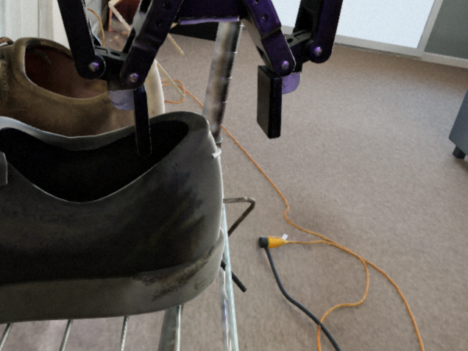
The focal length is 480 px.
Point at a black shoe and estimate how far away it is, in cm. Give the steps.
Position in the image: (36, 208)
Opposite edges: (15, 119), (47, 319)
Span in pixels = sqrt((47 - 15)^2 + (319 - 119)^2) = 203 px
Real span: about 11.0 cm
Distance = focal length * real span / span in pixels = 480 * 11.0 / 203 = 26.0 cm
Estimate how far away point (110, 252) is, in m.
0.254
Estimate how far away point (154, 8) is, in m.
0.215
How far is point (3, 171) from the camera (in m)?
0.223
